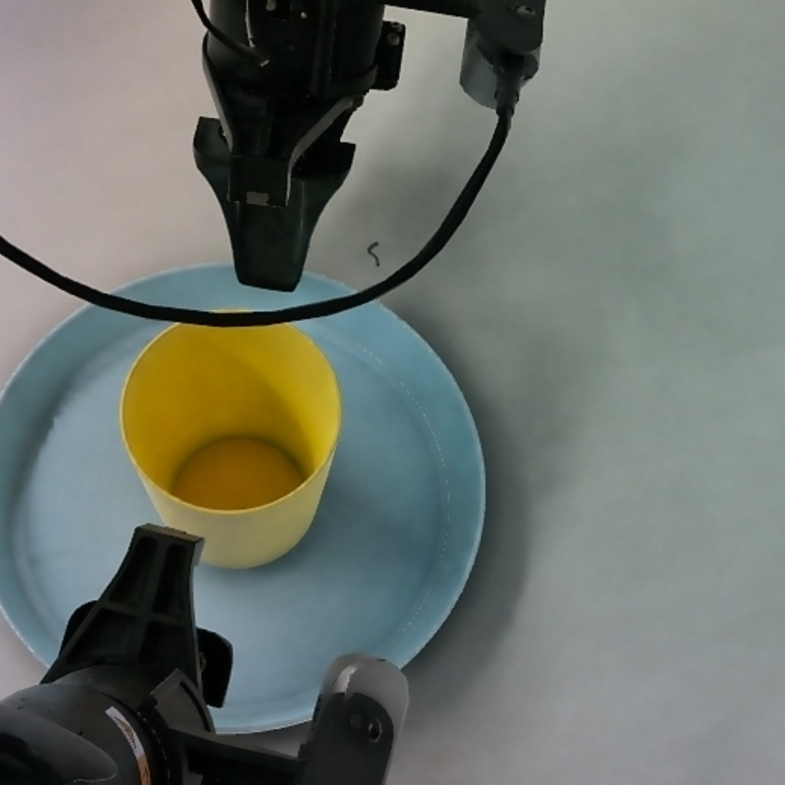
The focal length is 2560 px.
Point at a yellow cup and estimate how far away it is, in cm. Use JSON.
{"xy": [254, 422], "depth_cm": 94.6}
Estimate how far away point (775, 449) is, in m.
0.983
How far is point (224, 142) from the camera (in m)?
0.893
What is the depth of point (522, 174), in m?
1.021
